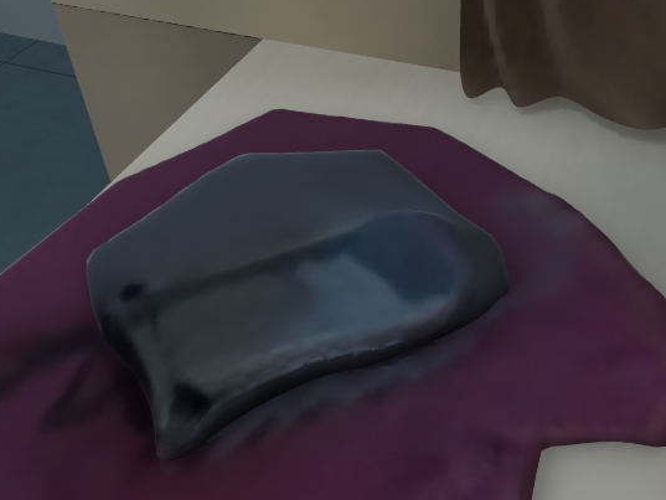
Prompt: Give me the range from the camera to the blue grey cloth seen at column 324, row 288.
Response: 33.4 cm

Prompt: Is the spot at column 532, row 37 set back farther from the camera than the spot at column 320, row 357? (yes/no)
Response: Yes

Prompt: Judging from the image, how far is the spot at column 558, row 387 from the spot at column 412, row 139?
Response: 21.0 cm

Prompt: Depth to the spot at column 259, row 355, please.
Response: 31.0 cm

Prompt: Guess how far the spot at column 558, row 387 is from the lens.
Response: 31.8 cm

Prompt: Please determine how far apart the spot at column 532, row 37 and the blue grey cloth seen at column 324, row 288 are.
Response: 26.4 cm

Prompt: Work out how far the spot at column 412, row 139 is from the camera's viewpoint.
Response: 47.4 cm

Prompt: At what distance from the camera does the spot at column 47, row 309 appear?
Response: 38.1 cm

